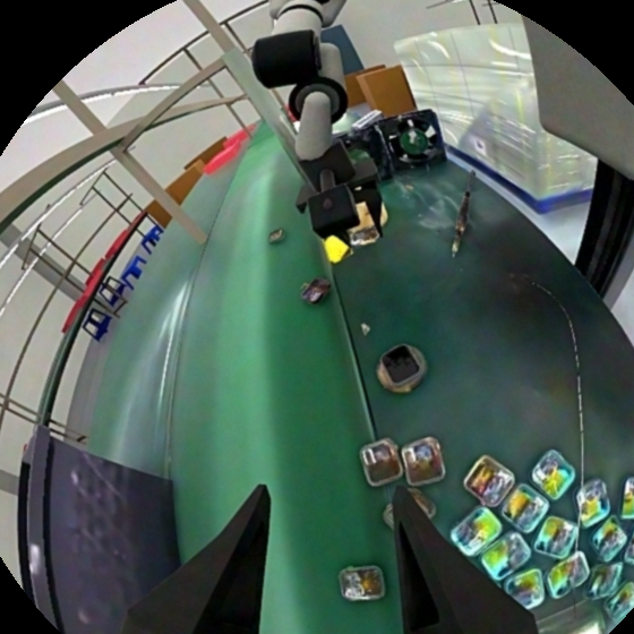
offset from gripper axis to pixel (84, 511) = Left by 30.8 cm, then down by 15.7 cm.
pixel (268, 471) L/R of the jaws = Left.
pixel (189, 394) left or right of hand = Left.
